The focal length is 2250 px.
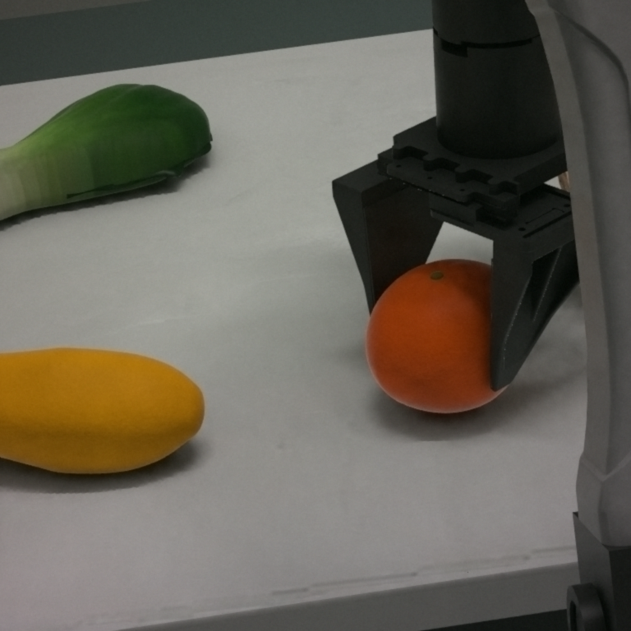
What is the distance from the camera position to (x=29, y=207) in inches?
50.31

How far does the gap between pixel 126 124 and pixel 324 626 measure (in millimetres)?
424

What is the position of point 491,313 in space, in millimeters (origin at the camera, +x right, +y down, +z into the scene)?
(79, -1, 1012)

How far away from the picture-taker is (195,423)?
103.1 cm

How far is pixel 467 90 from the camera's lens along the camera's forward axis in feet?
3.287

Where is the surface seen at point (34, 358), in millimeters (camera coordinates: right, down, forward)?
(-128, 20, 1030)

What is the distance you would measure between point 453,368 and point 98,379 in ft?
0.530

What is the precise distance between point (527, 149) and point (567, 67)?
29.9 cm

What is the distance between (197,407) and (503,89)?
0.201 m

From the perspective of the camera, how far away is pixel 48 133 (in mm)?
1288

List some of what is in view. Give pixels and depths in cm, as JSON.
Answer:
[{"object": "green leafy vegetable", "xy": [123, 158], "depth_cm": 127.8}, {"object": "yellow elongated fruit", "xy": [78, 388], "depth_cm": 101.8}, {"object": "orange fruit", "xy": [452, 350], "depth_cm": 102.3}]

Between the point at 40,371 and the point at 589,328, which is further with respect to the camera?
the point at 40,371

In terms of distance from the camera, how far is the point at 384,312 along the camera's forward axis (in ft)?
3.417

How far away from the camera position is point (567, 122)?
73.8 centimetres

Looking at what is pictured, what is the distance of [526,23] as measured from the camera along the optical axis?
38.78 inches

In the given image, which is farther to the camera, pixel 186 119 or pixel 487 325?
pixel 186 119

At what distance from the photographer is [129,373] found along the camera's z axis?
102.3cm

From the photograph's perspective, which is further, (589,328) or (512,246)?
(512,246)
